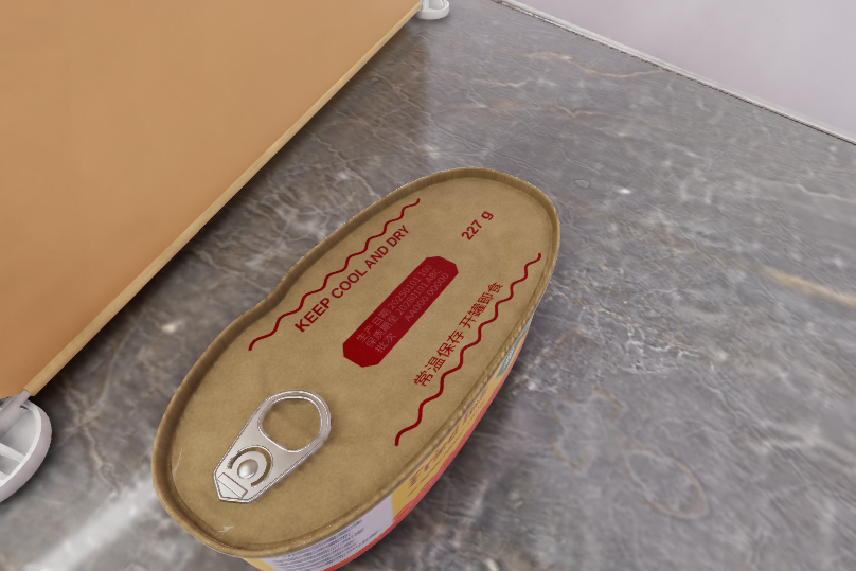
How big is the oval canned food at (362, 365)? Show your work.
True size ~ 15.2 cm
Endpoints: (210, 548), (518, 178)
Size in the image = sqrt((518 - 210)**2 + (548 - 178)**2) = 481 px
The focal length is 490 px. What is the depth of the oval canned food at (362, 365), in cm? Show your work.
Depth = focal length * true size / size in the image = 490 * 15.2 / 481 = 15.5 cm
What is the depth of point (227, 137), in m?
0.21
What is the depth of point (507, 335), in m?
0.14
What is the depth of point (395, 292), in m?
0.15
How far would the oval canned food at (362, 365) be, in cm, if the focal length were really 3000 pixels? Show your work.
Depth = focal length * true size / size in the image = 3000 * 15.2 / 481 = 94.8 cm
